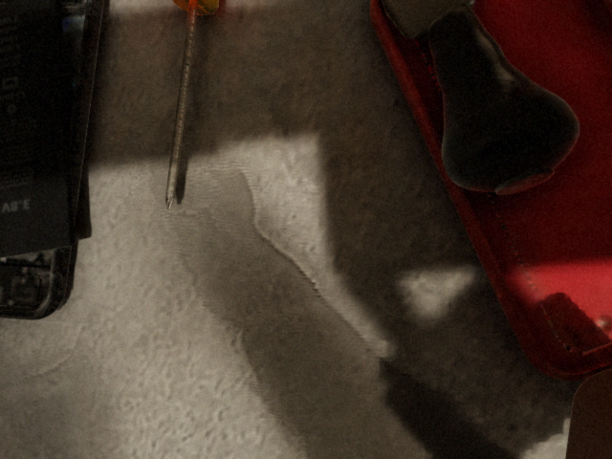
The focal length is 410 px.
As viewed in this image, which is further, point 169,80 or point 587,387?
point 169,80

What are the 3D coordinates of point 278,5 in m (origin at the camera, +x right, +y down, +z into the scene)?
(-0.010, -0.083, 0.151)

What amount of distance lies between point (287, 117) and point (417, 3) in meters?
0.06

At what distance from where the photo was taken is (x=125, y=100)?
0.15 metres

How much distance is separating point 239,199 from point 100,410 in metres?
0.09

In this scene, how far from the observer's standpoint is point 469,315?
0.428 ft

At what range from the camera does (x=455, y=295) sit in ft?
0.43

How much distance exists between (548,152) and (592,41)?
0.06m

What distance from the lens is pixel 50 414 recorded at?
0.457 ft

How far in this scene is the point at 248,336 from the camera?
0.447 ft

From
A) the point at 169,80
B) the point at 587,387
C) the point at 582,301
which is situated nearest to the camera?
the point at 587,387

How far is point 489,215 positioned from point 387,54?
63 mm

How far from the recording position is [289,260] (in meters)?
0.14

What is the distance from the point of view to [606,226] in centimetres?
12.8

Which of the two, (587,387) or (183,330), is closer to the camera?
(587,387)

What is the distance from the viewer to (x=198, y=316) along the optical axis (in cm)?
13.9

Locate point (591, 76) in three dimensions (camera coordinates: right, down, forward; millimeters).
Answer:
(93, -50, 134)

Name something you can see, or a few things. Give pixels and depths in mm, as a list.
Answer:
- yellow screwdriver (199, 5): 146 mm
